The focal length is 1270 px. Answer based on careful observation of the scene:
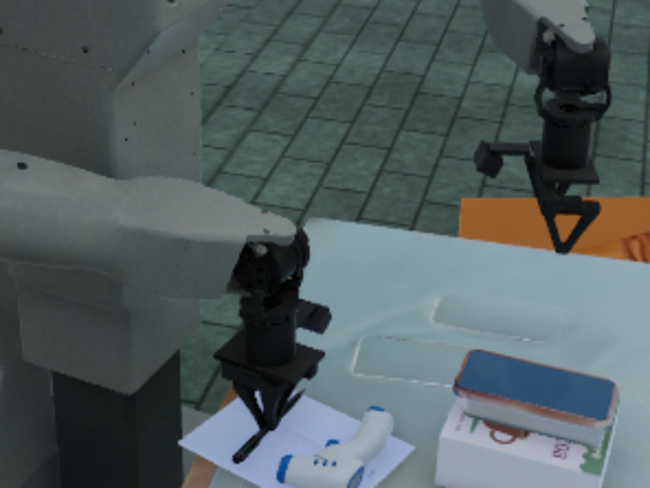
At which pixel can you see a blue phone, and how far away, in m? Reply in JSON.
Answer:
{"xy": [547, 381], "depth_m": 1.375}

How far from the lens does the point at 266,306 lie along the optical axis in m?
1.37

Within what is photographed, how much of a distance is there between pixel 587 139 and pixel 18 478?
0.82m

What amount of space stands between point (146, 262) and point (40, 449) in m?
0.52

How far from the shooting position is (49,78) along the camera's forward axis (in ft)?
4.28

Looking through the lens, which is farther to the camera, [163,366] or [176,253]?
[163,366]

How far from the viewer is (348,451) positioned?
1370 millimetres

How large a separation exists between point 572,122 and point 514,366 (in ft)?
0.92

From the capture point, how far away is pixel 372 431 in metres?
1.40

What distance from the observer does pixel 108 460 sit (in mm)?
1586

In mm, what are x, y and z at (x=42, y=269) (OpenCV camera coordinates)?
(-316, 28, 1436)

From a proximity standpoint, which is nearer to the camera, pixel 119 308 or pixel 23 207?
pixel 23 207

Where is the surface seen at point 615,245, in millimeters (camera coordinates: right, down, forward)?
(499, 2, 2162)

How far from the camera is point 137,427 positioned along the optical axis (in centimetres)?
155.4

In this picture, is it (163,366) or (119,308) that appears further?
(163,366)

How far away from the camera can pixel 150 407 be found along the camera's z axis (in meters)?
1.57

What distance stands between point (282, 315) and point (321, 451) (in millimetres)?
157

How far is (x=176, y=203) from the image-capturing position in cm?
126.6
